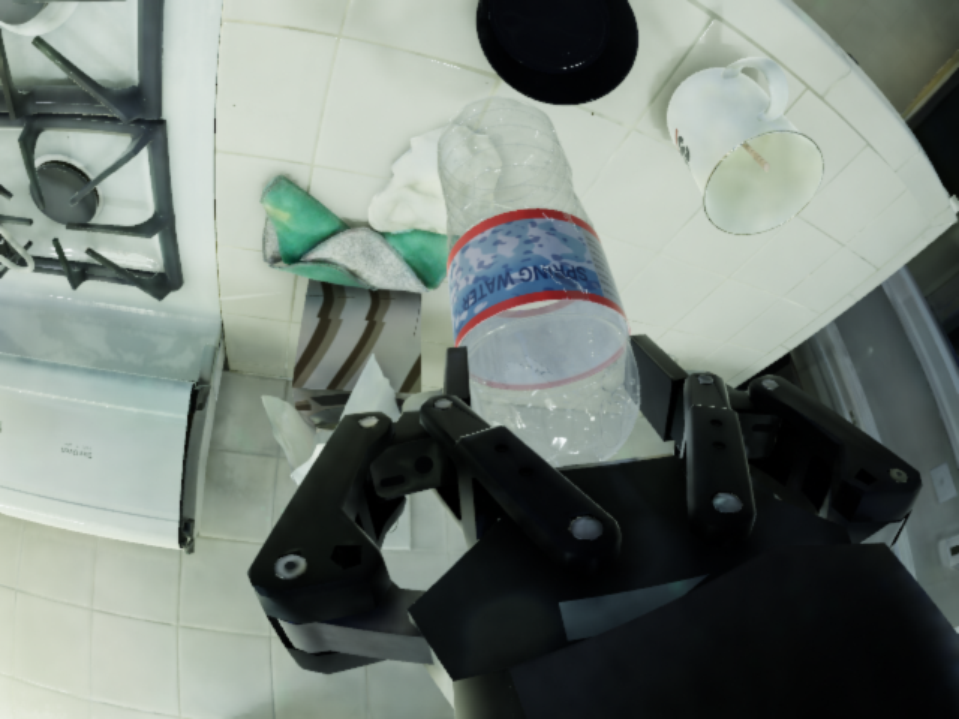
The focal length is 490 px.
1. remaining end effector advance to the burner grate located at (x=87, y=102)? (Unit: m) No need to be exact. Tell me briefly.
Around 0.17 metres to go.
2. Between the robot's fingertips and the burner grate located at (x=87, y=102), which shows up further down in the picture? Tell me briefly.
The robot's fingertips are further down in the picture.
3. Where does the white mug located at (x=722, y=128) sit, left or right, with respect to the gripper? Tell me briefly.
Going by the photo, right.
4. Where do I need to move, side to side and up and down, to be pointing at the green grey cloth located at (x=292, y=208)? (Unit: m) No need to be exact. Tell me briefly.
Just 0.16 metres left and 0.03 metres up.
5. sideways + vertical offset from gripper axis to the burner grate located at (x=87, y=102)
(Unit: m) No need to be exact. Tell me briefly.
Move the gripper 0.31 metres left and 0.15 metres up.
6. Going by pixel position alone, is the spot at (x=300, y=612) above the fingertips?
No.
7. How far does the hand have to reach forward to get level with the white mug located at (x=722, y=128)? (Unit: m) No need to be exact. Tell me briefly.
About 0.11 metres.
